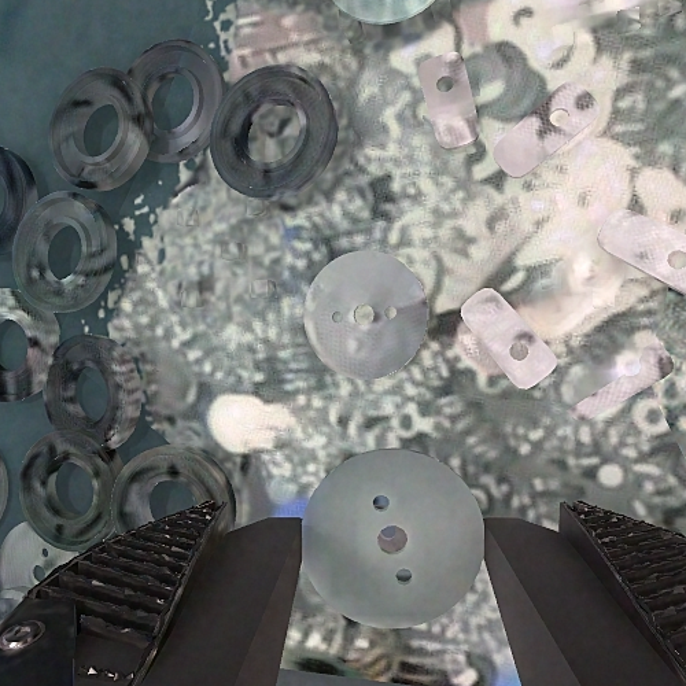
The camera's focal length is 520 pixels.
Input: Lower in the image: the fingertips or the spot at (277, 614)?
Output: The spot at (277, 614) is lower in the image.
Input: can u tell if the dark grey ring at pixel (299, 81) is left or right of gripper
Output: That's left.
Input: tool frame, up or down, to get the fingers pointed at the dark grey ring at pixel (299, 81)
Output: You'd move up.
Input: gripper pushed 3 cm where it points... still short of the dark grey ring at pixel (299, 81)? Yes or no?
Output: Yes
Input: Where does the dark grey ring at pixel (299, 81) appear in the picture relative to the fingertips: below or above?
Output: The dark grey ring at pixel (299, 81) appears above the fingertips in the picture.
